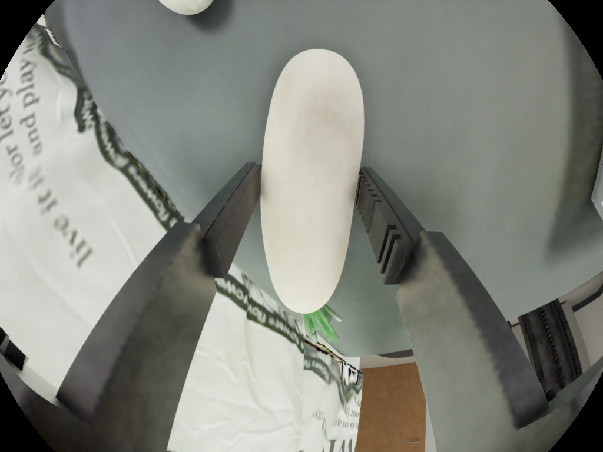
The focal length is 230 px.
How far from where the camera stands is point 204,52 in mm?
90

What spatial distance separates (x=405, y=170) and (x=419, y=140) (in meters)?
0.019

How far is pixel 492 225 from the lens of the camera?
125mm

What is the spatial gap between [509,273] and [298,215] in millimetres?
213

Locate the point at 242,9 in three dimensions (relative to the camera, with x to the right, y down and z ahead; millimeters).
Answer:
(-28, -105, 74)

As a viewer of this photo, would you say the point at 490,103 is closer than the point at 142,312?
No

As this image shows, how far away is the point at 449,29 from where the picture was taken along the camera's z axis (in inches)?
2.49

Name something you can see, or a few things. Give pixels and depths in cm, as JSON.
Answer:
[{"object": "white radish", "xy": [311, 159], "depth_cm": 6.7}]

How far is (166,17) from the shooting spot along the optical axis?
74 mm

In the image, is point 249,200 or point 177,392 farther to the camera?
point 249,200

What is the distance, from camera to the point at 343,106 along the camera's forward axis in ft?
0.198

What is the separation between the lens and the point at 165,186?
15.4cm

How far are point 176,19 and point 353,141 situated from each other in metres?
0.120

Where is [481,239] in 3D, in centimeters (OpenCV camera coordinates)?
(13.3, 1.0, 13.5)

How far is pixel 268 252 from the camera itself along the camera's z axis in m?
0.103

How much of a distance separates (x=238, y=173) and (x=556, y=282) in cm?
34.2

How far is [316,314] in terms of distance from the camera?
0.144 metres
